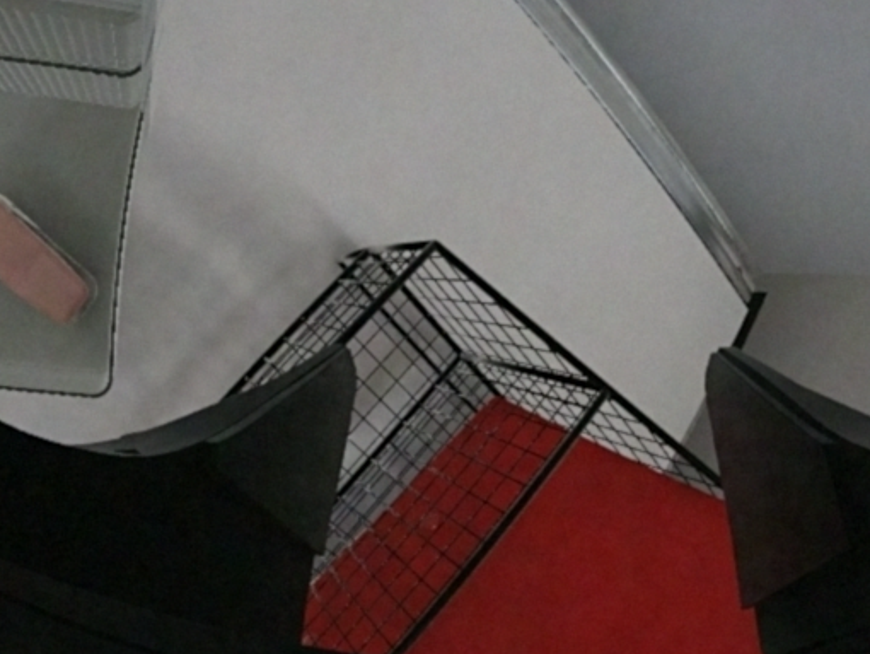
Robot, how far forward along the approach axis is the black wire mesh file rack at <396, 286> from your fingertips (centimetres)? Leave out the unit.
5.6

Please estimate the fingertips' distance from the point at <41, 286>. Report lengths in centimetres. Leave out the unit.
20.5

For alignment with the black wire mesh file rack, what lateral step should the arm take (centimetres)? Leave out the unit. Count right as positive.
-4.9

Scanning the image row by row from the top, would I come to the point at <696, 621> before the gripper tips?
no

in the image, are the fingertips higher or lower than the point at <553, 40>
lower

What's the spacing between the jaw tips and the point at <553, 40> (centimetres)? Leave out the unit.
34.5

